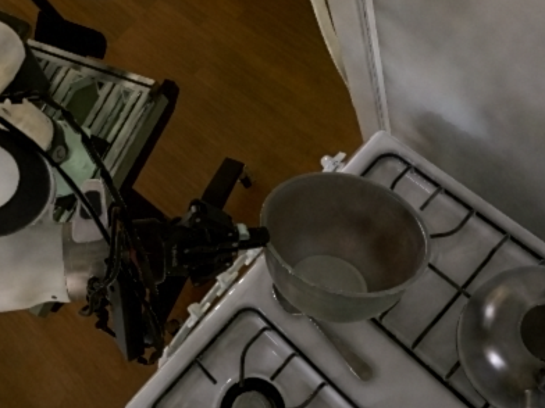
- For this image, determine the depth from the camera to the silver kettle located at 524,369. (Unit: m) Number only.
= 0.667
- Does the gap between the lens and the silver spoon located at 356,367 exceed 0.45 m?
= Yes.
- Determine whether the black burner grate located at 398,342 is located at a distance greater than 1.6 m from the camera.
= No.
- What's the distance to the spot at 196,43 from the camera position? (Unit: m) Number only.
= 2.284
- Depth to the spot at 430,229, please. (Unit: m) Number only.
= 0.915
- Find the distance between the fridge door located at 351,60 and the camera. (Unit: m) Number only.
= 1.068
